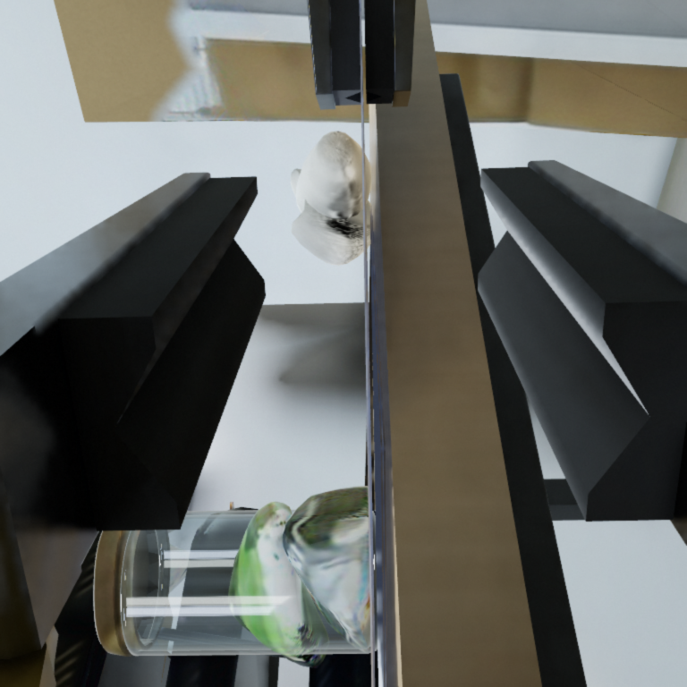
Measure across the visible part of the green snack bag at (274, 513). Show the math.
Physical size ≈ 2.7 cm
Opposite edges: (256, 523), (289, 506)
Size in pixels = √((289 - 256)² + (523 - 506)²) = 37 px
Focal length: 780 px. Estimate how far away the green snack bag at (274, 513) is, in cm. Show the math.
Distance from the camera = focal length · physical size / size in pixels = 780 · 2.7 / 37 = 56.9 cm
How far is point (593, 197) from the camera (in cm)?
9.4
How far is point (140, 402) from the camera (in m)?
0.072
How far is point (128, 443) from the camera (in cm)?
6.6
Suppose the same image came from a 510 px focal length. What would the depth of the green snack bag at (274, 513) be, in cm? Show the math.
Distance from the camera = focal length · physical size / size in pixels = 510 · 2.7 / 37 = 37.2 cm
